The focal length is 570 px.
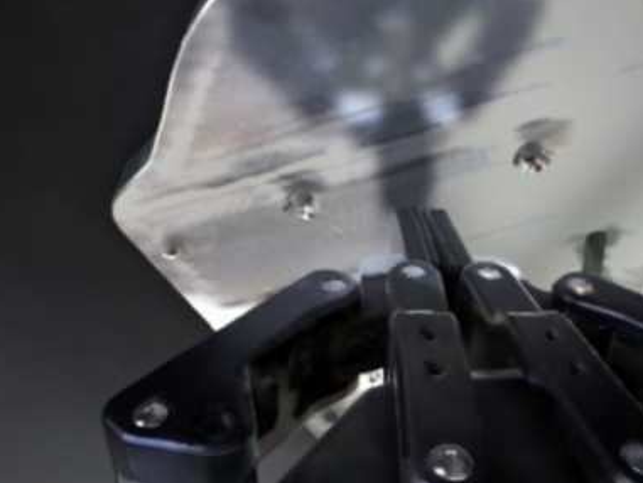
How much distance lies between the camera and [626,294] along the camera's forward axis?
0.387 feet

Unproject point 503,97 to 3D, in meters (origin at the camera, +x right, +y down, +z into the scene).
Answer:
(0.049, -0.039, 0.151)

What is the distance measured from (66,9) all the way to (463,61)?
0.348 feet

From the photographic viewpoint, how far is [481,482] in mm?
70

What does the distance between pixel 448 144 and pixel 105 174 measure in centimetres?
11.2

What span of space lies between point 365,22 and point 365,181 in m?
0.048

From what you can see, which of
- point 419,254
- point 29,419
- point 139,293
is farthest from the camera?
point 29,419

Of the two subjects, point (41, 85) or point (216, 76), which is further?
point (41, 85)

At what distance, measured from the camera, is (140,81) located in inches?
6.58

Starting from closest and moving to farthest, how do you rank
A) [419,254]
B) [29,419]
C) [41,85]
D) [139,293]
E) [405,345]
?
[405,345]
[419,254]
[41,85]
[139,293]
[29,419]

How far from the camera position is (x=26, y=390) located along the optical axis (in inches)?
10.88

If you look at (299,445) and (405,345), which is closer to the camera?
(405,345)

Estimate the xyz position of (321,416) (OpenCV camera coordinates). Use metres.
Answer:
(0.000, 0.081, 0.262)

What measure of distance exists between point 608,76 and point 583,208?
0.151 ft

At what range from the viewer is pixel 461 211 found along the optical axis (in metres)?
0.179

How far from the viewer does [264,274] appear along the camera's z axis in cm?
19.6

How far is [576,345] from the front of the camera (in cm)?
9.5

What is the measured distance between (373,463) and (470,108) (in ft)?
0.344

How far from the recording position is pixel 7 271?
22.0 centimetres

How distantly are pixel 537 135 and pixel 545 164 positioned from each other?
0.038ft

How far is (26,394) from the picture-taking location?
278 millimetres

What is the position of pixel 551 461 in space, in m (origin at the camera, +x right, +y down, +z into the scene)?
(0.033, 0.032, 0.081)

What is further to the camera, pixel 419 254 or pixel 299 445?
pixel 299 445
